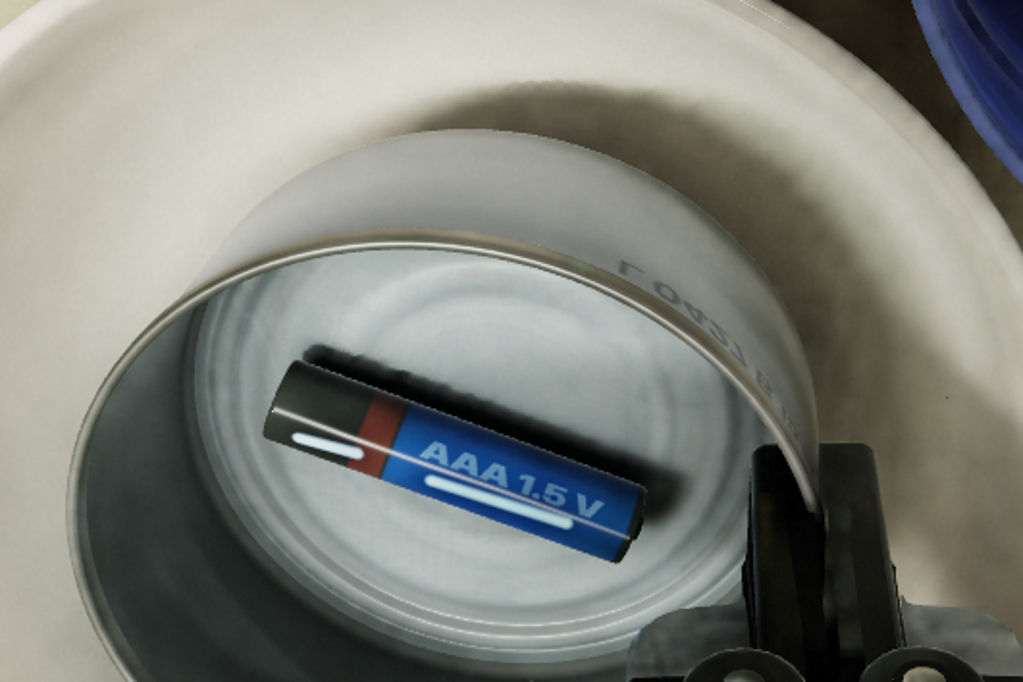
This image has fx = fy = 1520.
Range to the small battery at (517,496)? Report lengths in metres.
0.191 metres
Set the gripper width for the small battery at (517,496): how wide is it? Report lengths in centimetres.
1.0 centimetres
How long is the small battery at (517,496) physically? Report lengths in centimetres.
4.8 centimetres
